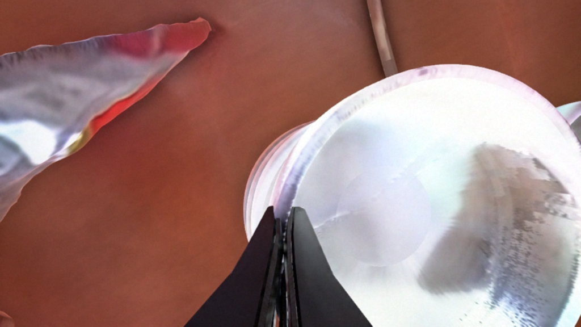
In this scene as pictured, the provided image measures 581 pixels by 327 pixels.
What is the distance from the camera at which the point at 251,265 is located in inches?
2.93

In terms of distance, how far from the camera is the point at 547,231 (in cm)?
13.4

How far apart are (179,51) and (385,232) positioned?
161mm

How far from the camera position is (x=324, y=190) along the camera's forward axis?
14.6 cm

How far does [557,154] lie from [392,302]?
0.285 feet

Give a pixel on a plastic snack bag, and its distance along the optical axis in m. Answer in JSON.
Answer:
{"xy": [57, 107], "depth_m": 0.163}

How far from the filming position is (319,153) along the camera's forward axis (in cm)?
14.0

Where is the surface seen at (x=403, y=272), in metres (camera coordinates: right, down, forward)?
(0.051, 0.049, 0.156)

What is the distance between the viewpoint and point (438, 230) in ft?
0.52

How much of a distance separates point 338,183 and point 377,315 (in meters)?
0.06

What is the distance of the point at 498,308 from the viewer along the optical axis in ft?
0.46

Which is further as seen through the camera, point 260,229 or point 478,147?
point 478,147

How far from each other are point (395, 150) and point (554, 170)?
5.6 cm

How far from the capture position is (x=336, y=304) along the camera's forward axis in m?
0.06

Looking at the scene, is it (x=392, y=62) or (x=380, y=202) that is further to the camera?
(x=392, y=62)

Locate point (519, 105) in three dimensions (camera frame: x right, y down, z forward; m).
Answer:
(0.076, -0.019, 0.115)

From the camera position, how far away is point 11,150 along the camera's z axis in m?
0.16

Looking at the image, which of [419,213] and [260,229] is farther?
[419,213]
